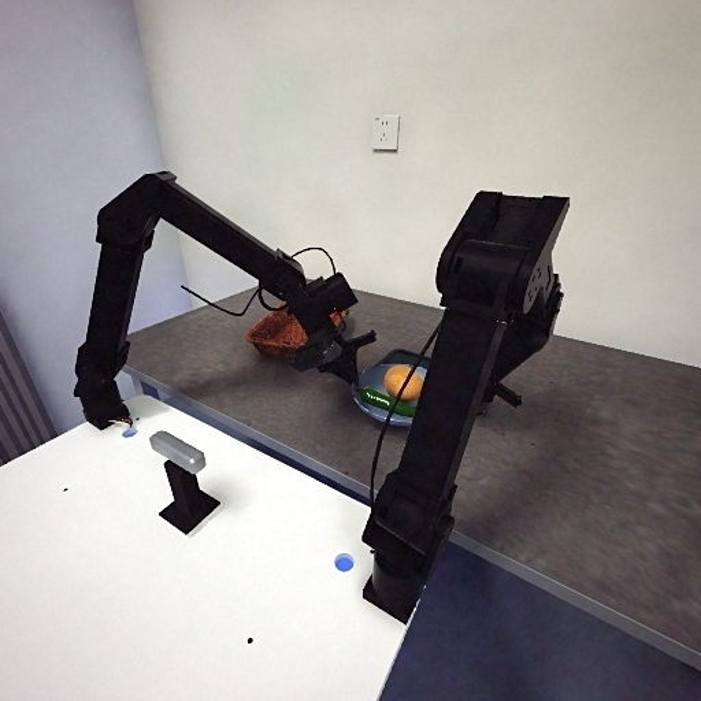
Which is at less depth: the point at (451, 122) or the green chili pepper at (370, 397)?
The green chili pepper at (370, 397) sits closer.
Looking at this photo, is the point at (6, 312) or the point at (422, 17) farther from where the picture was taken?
The point at (6, 312) lies farther out.
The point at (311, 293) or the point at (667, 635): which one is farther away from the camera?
That would be the point at (311, 293).
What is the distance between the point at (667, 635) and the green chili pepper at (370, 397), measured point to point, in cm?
It's about 48 centimeters.
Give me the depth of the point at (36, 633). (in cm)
I'd say 40 centimeters.
